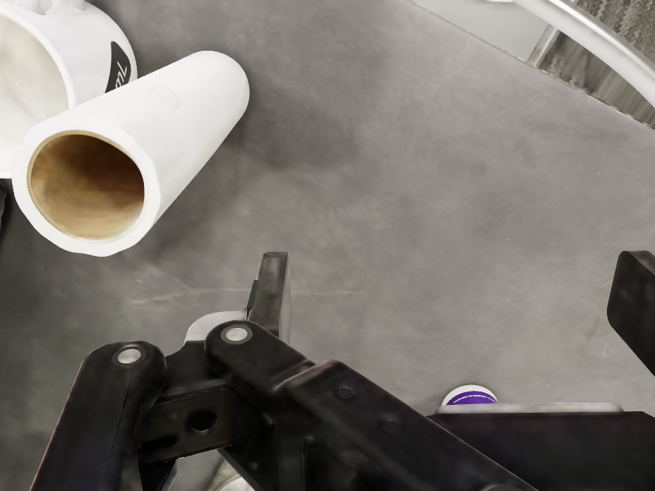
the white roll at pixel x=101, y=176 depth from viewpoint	25.8 centimeters.
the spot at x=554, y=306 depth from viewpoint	45.9 centimeters.
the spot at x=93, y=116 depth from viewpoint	19.8 centimeters.
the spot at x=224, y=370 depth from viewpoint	10.3 centimeters.
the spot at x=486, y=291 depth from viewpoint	45.4 centimeters.
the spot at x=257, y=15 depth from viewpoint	37.5 centimeters.
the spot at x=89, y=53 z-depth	31.8 centimeters.
